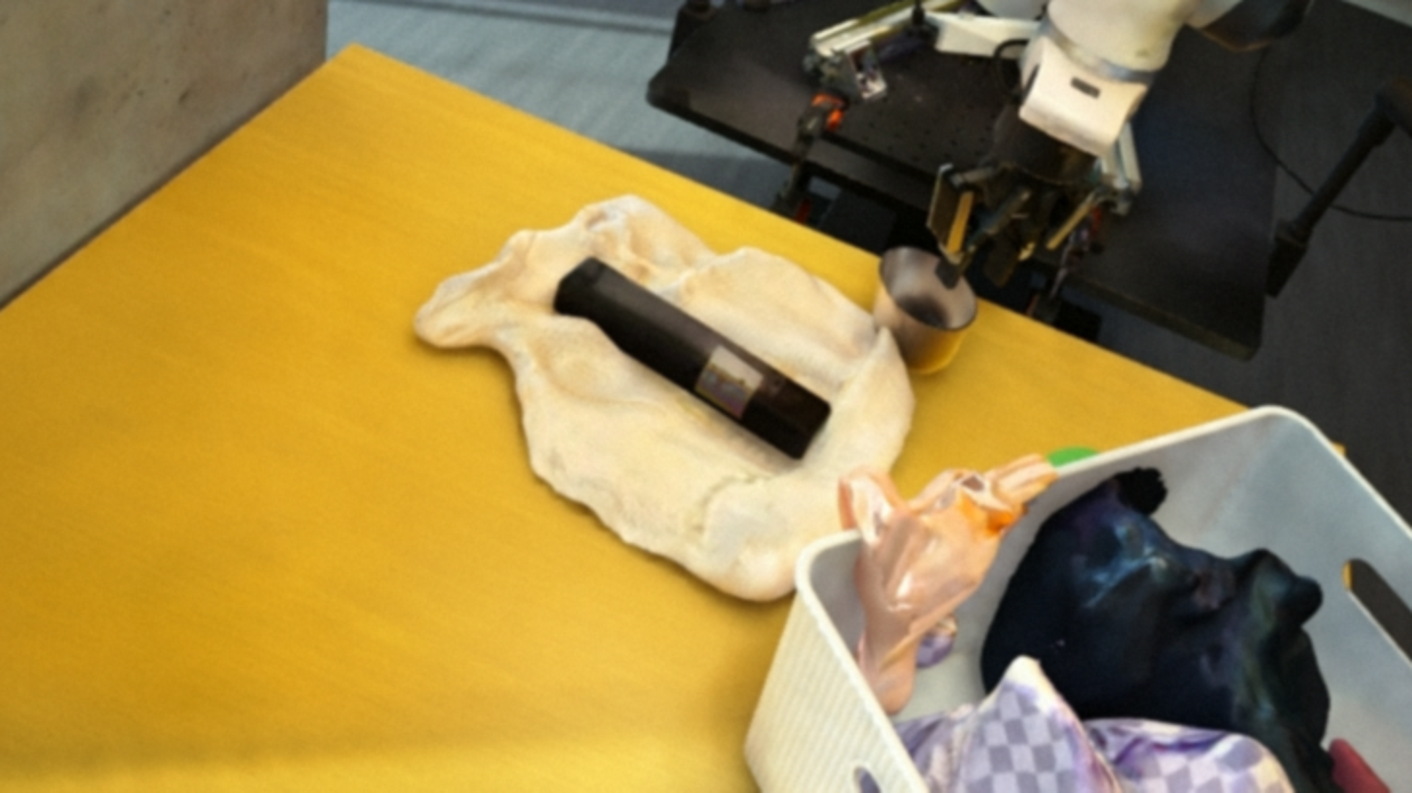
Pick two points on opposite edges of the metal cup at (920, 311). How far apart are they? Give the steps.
True size ≈ 7.6 cm
Edges: (876, 285), (962, 337)
Size in the image = √((962 - 876)² + (337 - 285)²) = 100 px
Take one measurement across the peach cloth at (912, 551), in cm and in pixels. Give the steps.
True size ≈ 8.5 cm
Edges: (838, 501), (973, 592)
Size in the image = √((973 - 838)² + (592 - 501)²) = 163 px
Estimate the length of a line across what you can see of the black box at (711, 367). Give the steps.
True size ≈ 21.1 cm
Edges: (562, 275), (820, 435)
Size in the image = √((820 - 562)² + (435 - 275)²) = 304 px
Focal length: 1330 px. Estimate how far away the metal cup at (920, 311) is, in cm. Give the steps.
Depth = focal length · true size / size in the image = 1330 · 7.6 / 100 = 101.1 cm
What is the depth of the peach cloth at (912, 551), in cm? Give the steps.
Depth = focal length · true size / size in the image = 1330 · 8.5 / 163 = 69.4 cm
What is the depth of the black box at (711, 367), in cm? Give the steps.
Depth = focal length · true size / size in the image = 1330 · 21.1 / 304 = 92.3 cm
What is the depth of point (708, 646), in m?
0.794
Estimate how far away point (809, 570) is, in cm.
66.3
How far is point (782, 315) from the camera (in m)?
1.014
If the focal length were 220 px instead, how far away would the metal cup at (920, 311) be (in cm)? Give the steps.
Depth = focal length · true size / size in the image = 220 · 7.6 / 100 = 16.7 cm
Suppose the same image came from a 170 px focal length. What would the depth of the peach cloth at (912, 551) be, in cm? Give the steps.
Depth = focal length · true size / size in the image = 170 · 8.5 / 163 = 8.9 cm
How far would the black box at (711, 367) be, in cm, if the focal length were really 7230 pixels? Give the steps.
Depth = focal length · true size / size in the image = 7230 · 21.1 / 304 = 501.8 cm
